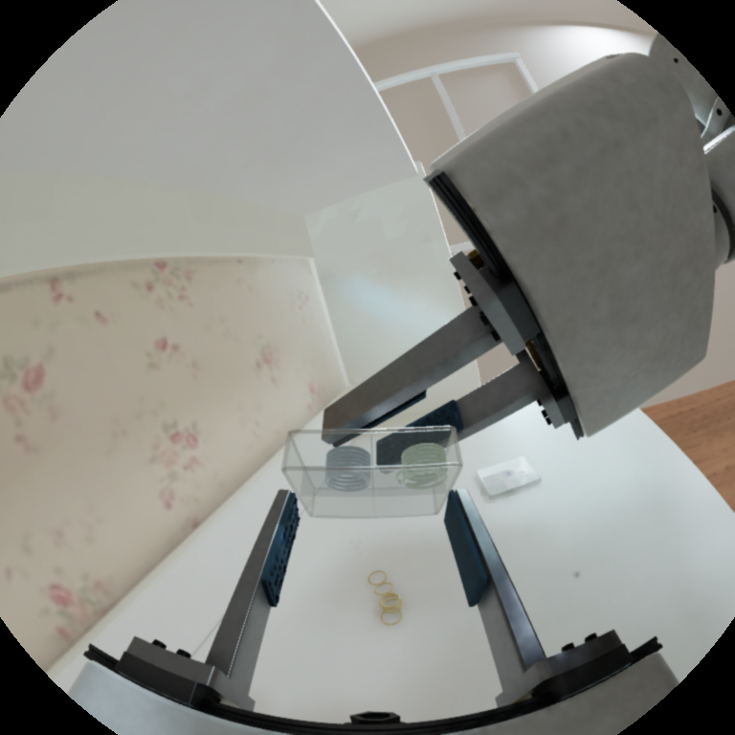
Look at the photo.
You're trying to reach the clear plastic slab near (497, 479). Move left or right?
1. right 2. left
1
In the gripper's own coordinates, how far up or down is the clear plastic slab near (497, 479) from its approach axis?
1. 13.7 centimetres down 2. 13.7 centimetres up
1
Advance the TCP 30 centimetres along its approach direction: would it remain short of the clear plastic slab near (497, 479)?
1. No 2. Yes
1
